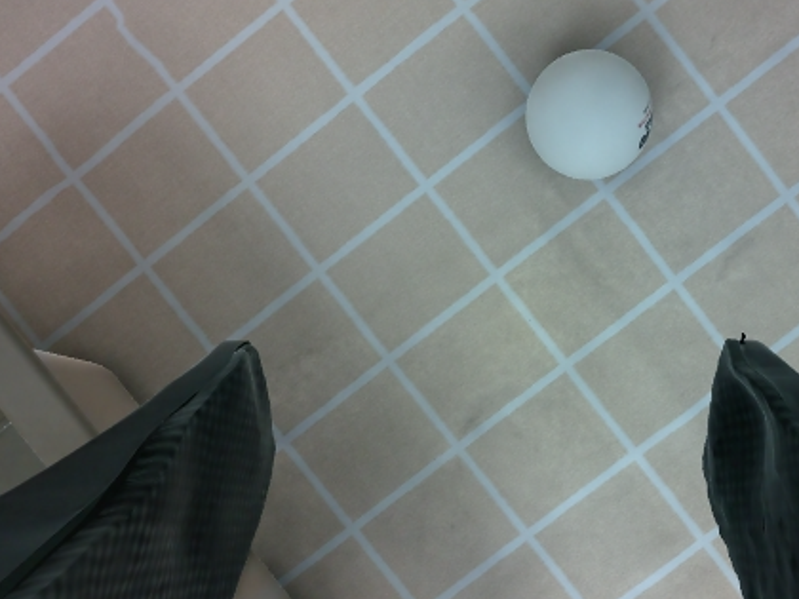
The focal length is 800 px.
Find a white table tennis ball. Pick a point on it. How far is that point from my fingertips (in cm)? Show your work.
Where the fingertips would meet: at (500, 388), depth ≈ 11.8 cm
White table tennis ball: at (571, 116), depth ≈ 23.7 cm
Forward = object depth − fingertip depth = 23.7 − 11.8 = 11.9 cm
Right of the fingertips ≈ 1.9 cm
Down from the fingertips ≈ -6.8 cm
Straight-line distance = √(forward² + right² + down²) = √(11.9² + 1.9² + (-6.8)²) = 13.8 cm
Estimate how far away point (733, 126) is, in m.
0.273
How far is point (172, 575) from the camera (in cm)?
8.7
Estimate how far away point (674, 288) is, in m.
0.277
